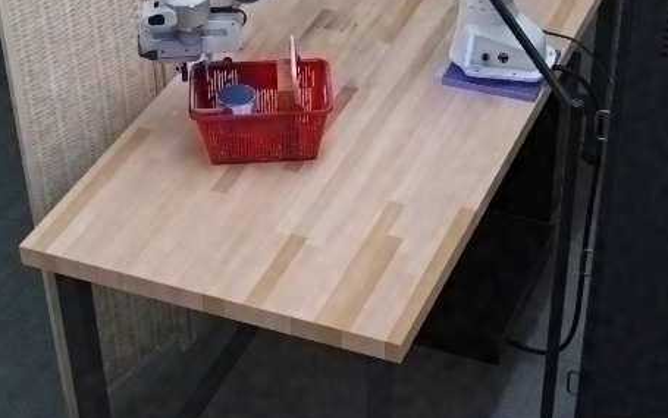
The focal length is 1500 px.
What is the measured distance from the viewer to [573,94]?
400.3 cm

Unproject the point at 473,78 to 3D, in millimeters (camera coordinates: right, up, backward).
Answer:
(297, 278, -3217)

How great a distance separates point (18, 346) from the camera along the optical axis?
3747mm

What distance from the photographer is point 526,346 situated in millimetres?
3657

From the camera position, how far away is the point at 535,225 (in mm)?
3965

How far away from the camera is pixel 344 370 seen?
365.8 centimetres

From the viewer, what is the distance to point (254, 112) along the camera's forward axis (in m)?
3.012

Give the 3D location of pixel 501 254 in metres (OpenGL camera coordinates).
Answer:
(0.430, -0.117, -3.868)

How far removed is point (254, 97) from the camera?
299.6cm

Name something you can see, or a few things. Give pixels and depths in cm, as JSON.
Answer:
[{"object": "red basket", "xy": [260, 81], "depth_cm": 307.1}]

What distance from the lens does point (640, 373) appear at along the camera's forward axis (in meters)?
3.003
